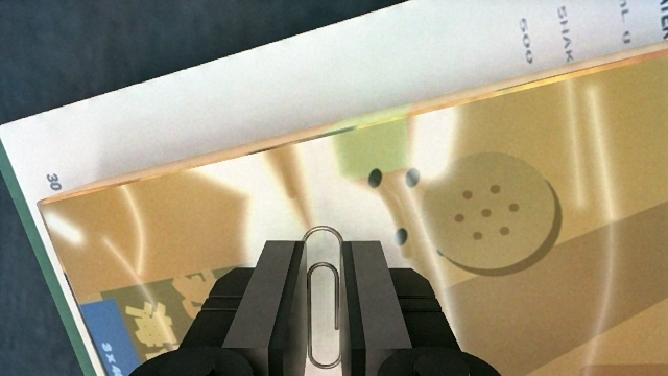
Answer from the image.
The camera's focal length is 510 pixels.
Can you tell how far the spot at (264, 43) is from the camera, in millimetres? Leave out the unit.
140
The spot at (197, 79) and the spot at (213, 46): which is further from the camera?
spot at (213, 46)
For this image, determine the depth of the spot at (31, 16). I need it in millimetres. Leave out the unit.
155
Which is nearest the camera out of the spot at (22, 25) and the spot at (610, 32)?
spot at (610, 32)
